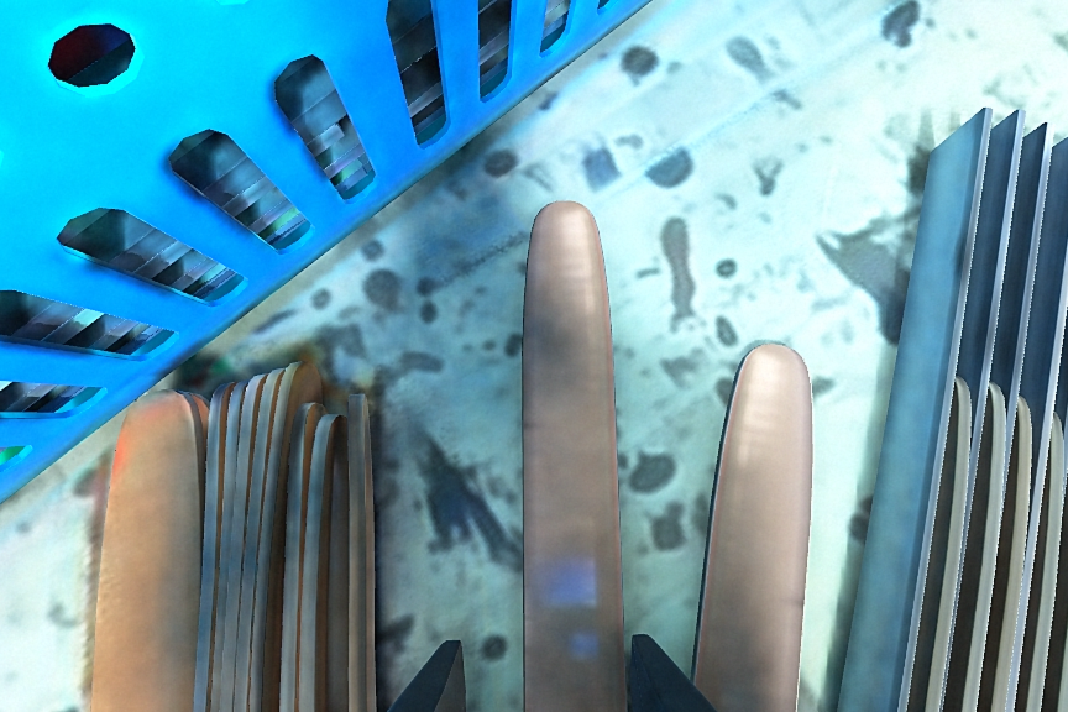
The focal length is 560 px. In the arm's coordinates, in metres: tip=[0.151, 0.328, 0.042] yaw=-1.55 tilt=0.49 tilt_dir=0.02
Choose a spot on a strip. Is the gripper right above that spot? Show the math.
Strip: pixel (355, 418)
Going straight down, the gripper lands at: (546, 636)
Gap right in the image ≈ -0.038 m
Gap up in the image ≈ 0.046 m
Image right, in the arm's axes = (cos(yaw), sin(yaw)) = (cos(-1.55), sin(-1.55)) = (0.021, -1.000)
Image up, in the arm's axes = (-sin(yaw), cos(yaw)) = (1.000, 0.021)
Move = gap right × image right + gap up × image up = -0.038 × (0.021, -1.000) + 0.046 × (1.000, 0.021) = (0.045, 0.039) m
Target = tip + move = (0.151, 0.328) + (0.045, 0.039) = (0.196, 0.367) m
Length of the move = √(0.045² + 0.039²) = 0.060 m
Lined up (within 0.02 m)? 0.060 ≥ 0.02, so no
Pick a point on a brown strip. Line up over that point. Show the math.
Brown strip: pixel (577, 334)
Going straight down, the gripper lands at: (546, 636)
Gap right in the image ≈ 0.009 m
Gap up in the image ≈ 0.065 m
Image right, in the arm's axes = (cos(yaw), sin(yaw)) = (cos(-1.55), sin(-1.55)) = (0.021, -1.000)
Image up, in the arm's axes = (-sin(yaw), cos(yaw)) = (1.000, 0.021)
Move = gap right × image right + gap up × image up = 0.009 × (0.021, -1.000) + 0.065 × (1.000, 0.021) = (0.065, -0.008) m
Target = tip + move = (0.151, 0.328) + (0.065, -0.008) = (0.216, 0.320) m
Length of the move = √(0.065² + (-0.008)²) = 0.065 m
Lined up to begin with (within 0.02 m)? 0.065 ≥ 0.02, so no
